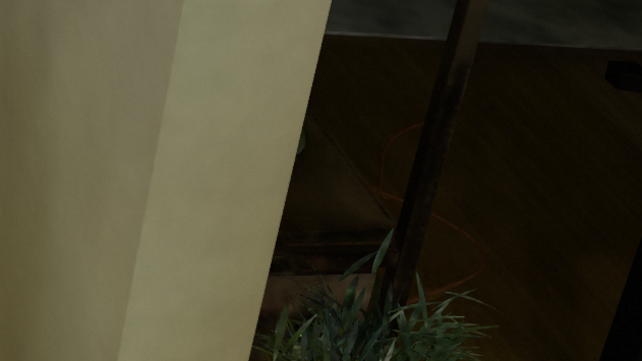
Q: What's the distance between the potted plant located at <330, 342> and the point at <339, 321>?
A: Approx. 0.05 metres.
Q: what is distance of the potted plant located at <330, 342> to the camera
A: Approx. 1.69 metres.
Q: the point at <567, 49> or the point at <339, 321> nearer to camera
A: The point at <339, 321>.
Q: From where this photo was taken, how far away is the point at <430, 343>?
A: Approx. 1.73 metres.
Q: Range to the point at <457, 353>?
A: Approx. 1.75 metres.
